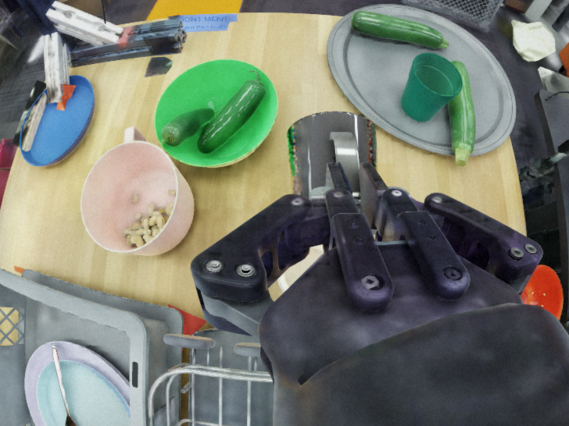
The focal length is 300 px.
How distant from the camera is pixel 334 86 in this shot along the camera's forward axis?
41.5 centimetres

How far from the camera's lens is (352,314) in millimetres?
74

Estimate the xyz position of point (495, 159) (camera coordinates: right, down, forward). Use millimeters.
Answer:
(333, -76, 384)

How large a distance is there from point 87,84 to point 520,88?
6.517 ft

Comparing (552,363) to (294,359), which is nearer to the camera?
(552,363)

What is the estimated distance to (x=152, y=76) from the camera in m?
0.428

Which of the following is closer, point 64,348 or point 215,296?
point 215,296

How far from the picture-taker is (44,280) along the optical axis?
335 mm

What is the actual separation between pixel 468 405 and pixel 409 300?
4.9 cm

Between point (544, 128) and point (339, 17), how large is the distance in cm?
43.3

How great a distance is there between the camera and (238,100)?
1.111ft

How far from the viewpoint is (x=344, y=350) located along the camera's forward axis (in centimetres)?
6.5

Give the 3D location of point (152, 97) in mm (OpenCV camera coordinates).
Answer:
(-213, -181, 418)

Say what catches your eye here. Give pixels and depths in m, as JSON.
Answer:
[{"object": "dark green cup", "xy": [442, 84], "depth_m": 0.362}, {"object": "pink container", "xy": [111, 203], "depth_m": 0.347}, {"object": "green vegetable", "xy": [370, 19], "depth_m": 0.399}]

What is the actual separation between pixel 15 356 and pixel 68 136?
0.375 metres

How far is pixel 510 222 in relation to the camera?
0.360 m

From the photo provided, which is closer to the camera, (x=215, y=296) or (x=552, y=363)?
(x=552, y=363)

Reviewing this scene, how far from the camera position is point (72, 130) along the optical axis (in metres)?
0.407
